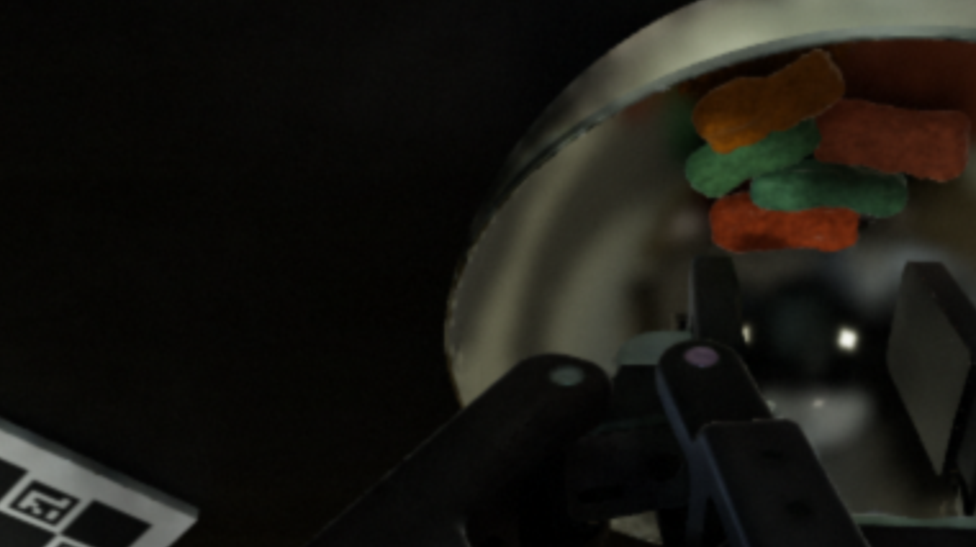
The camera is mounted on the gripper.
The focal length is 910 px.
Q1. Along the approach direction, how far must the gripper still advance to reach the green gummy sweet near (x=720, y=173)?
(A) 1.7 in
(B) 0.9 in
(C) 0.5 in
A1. B

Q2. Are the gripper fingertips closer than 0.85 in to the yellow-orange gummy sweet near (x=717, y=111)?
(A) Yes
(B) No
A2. B

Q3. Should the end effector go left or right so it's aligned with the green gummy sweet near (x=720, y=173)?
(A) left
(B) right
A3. A

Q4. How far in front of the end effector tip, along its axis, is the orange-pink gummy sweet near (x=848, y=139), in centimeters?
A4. 2.0 cm.

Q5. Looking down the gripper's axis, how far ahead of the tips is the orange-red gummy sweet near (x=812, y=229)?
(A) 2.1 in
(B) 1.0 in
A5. B

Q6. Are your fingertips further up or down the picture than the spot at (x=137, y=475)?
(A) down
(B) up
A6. B

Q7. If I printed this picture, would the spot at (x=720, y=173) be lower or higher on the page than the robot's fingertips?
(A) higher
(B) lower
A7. A

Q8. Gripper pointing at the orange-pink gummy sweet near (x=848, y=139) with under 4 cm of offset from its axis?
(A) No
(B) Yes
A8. B

